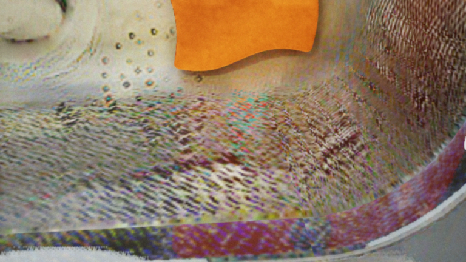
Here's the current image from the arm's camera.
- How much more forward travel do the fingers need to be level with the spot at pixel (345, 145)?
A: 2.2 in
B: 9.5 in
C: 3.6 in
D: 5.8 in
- C: 3.6 in
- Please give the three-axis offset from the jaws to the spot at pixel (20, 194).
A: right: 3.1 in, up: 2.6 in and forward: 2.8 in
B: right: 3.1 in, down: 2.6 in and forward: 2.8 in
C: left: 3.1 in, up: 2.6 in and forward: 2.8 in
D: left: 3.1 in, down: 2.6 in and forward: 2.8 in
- D: left: 3.1 in, down: 2.6 in and forward: 2.8 in
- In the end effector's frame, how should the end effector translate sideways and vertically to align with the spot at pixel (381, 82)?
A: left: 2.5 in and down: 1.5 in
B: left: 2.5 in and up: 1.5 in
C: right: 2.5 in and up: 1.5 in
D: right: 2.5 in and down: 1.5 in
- D: right: 2.5 in and down: 1.5 in
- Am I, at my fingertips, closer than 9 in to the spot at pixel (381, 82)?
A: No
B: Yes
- B: Yes
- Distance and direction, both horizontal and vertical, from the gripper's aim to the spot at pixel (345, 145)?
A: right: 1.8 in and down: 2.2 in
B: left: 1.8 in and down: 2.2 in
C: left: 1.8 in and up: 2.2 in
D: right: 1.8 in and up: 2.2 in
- A: right: 1.8 in and down: 2.2 in
